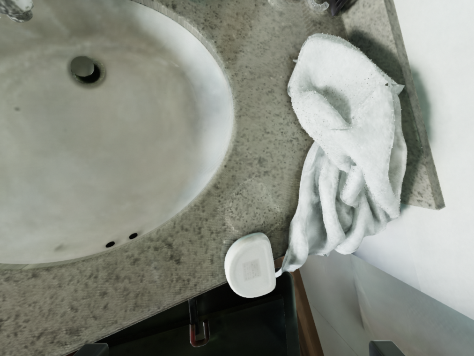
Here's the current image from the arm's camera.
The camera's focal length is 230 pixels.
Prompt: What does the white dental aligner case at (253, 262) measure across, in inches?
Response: 2.7 in

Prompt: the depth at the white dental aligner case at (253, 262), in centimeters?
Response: 30.9 cm

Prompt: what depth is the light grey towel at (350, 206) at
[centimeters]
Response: 38.2 cm

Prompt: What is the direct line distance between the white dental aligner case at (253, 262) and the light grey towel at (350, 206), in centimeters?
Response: 18.8 cm

